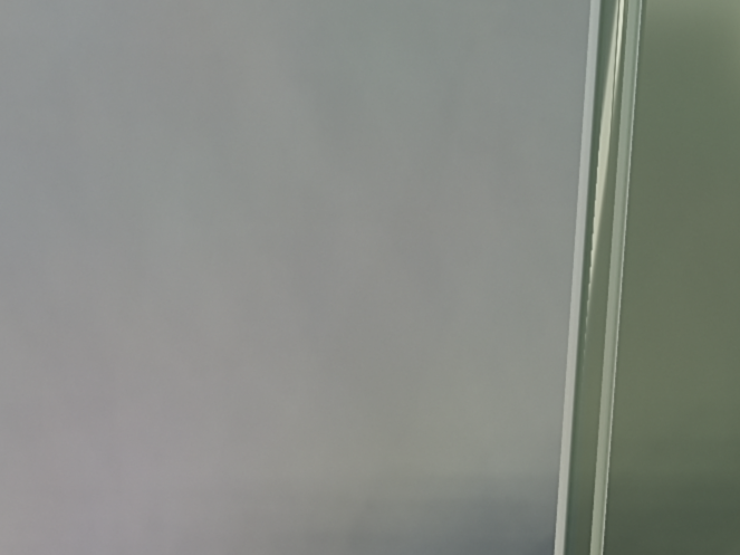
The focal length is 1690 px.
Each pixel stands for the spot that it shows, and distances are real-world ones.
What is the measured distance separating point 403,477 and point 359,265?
0.013 meters

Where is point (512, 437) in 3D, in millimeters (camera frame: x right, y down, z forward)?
(8, 9, 96)

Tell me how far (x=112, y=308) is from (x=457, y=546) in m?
0.024

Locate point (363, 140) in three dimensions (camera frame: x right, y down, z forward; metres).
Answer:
(0.000, -0.007, 0.090)

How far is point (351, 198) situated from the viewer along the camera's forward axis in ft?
0.299

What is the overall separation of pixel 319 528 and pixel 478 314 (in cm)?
1.6

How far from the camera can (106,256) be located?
3.67 inches

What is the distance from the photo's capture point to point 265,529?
0.324 ft

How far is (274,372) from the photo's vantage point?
0.312 feet

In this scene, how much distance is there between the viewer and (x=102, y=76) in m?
0.089

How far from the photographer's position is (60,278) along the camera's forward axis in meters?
0.094

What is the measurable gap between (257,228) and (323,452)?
0.046 feet

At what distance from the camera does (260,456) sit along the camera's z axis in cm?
9.7

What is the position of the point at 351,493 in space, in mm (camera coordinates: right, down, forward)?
(-1, 12, 98)

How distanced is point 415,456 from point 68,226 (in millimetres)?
23

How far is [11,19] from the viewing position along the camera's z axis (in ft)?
0.291

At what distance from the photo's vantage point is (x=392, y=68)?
88mm

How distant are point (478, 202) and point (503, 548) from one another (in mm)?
21
